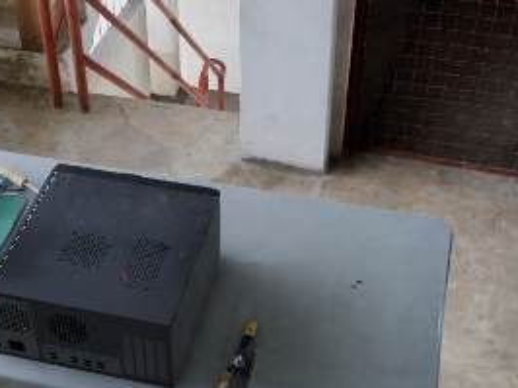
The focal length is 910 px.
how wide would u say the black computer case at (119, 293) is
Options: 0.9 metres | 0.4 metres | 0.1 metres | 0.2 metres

0.4 metres

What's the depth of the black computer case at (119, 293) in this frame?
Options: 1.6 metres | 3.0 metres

1.6 metres

